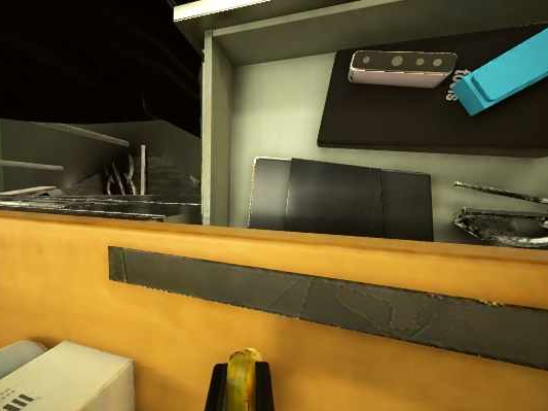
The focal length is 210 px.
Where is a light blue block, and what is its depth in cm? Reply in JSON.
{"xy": [516, 75], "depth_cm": 16.2}
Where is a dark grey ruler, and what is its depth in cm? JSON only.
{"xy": [331, 303], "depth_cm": 11.4}
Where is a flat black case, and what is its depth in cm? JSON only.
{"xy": [445, 150], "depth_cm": 21.1}
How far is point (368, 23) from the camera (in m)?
0.206
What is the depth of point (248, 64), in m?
0.278
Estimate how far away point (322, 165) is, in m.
0.240
